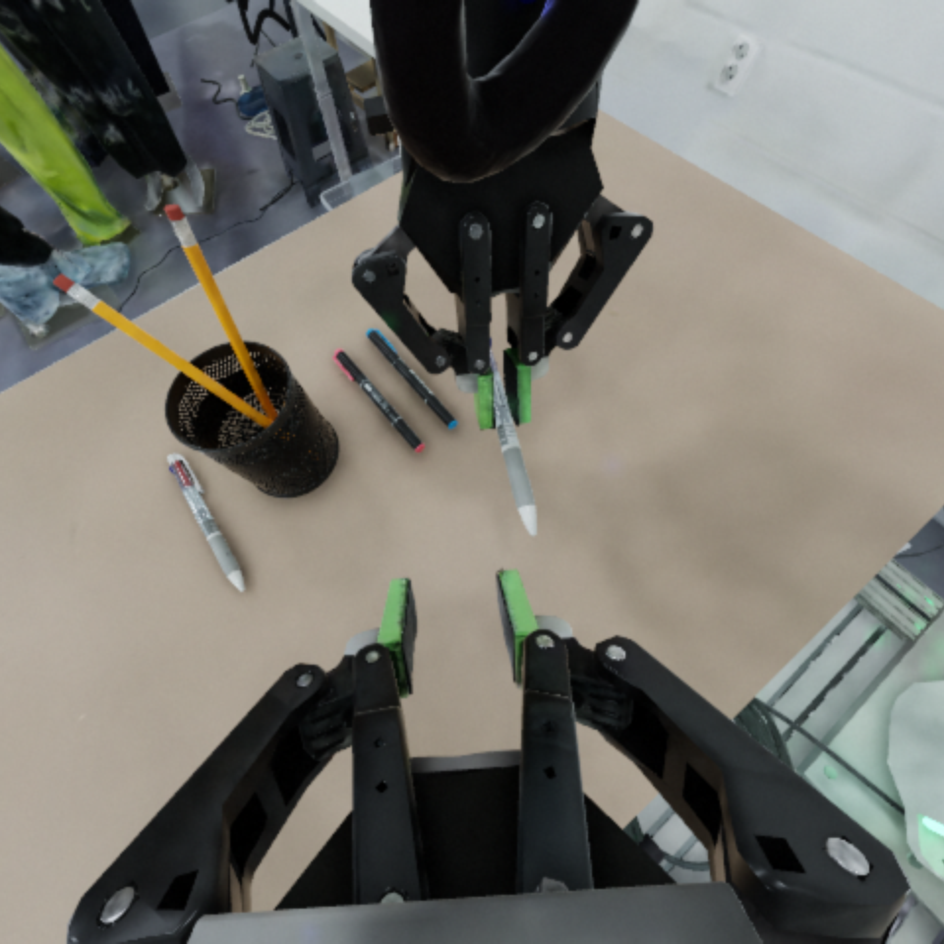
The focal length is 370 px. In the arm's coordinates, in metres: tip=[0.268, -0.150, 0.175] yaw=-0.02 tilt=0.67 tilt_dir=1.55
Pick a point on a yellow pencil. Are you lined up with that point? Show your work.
Yellow pencil: pixel (238, 404)
Where the gripper would land if lowered straight down: (458, 601)
Error right in the picture ≈ -0.142 m
Error up in the picture ≈ 0.143 m
Picture right, in the arm's axes = (cos(yaw), sin(yaw)) = (cos(-0.02), sin(-0.02)) = (1.000, -0.020)
Picture up, in the arm's axes = (-sin(yaw), cos(yaw)) = (0.020, 1.000)
Move = error right × picture right + error up × picture up = -0.142 × (1.000, -0.020) + 0.143 × (0.020, 1.000) = (-0.139, 0.146) m
Goal = tip + move = (0.268, -0.150) + (-0.139, 0.146) = (0.129, -0.004) m
Distance to move = √((-0.139)² + 0.146²) = 0.202 m
Lined up (within 0.02 m)? 0.202 ≥ 0.02, so no
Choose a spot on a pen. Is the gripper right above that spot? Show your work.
Pen: pixel (518, 476)
Where the gripper would land if lowered straight down: (458, 601)
Error right in the picture ≈ 0.040 m
Error up in the picture ≈ 0.061 m
Picture right, in the arm's axes = (cos(yaw), sin(yaw)) = (cos(-0.02), sin(-0.02)) = (1.000, -0.020)
Picture up, in the arm's axes = (-sin(yaw), cos(yaw)) = (0.020, 1.000)
Move = error right × picture right + error up × picture up = 0.040 × (1.000, -0.020) + 0.061 × (0.020, 1.000) = (0.041, 0.060) m
Goal = tip + move = (0.268, -0.150) + (0.041, 0.060) = (0.309, -0.090) m
Distance to move = √(0.041² + 0.060²) = 0.073 m
Lined up (within 0.02 m)? 0.073 ≥ 0.02, so no
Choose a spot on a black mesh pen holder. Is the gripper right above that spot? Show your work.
Black mesh pen holder: pixel (274, 478)
Where the gripper would land if lowered straight down: (458, 601)
Error right in the picture ≈ -0.128 m
Error up in the picture ≈ 0.096 m
Picture right, in the arm's axes = (cos(yaw), sin(yaw)) = (cos(-0.02), sin(-0.02)) = (1.000, -0.020)
Picture up, in the arm's axes = (-sin(yaw), cos(yaw)) = (0.020, 1.000)
Move = error right × picture right + error up × picture up = -0.128 × (1.000, -0.020) + 0.096 × (0.020, 1.000) = (-0.126, 0.099) m
Goal = tip + move = (0.268, -0.150) + (-0.126, 0.099) = (0.142, -0.051) m
Distance to move = √((-0.126)² + 0.099²) = 0.160 m
Lined up (within 0.02 m)? 0.160 ≥ 0.02, so no
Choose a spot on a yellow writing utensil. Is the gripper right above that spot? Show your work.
Yellow writing utensil: pixel (213, 290)
Where the gripper would land if lowered straight down: (458, 601)
Error right in the picture ≈ -0.123 m
Error up in the picture ≈ 0.176 m
Picture right, in the arm's axes = (cos(yaw), sin(yaw)) = (cos(-0.02), sin(-0.02)) = (1.000, -0.020)
Picture up, in the arm's axes = (-sin(yaw), cos(yaw)) = (0.020, 1.000)
Move = error right × picture right + error up × picture up = -0.123 × (1.000, -0.020) + 0.176 × (0.020, 1.000) = (-0.119, 0.178) m
Goal = tip + move = (0.268, -0.150) + (-0.119, 0.178) = (0.149, 0.028) m
Distance to move = √((-0.119)² + 0.178²) = 0.214 m
Lined up (within 0.02 m)? 0.214 ≥ 0.02, so no
